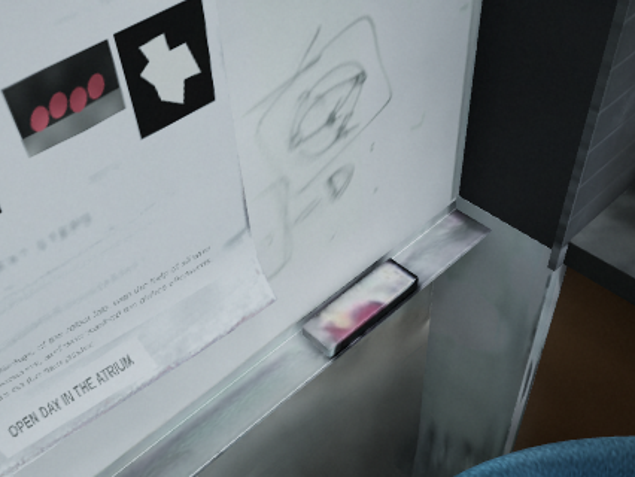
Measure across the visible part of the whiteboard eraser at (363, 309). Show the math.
Real span ≈ 4.7 cm
Opposite edges: (348, 290), (373, 321)
Span in the image = sqrt((373 - 348)^2 + (321 - 290)^2) = 40 px
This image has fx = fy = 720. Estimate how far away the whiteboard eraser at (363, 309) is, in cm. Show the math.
Distance = focal length * real span / span in the image = 720 * 4.7 / 40 = 84.6 cm
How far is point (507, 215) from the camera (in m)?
0.866
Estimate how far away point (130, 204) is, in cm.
51.6
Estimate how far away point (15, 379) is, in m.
0.537
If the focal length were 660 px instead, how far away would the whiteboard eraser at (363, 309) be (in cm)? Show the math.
Distance = focal length * real span / span in the image = 660 * 4.7 / 40 = 77.5 cm
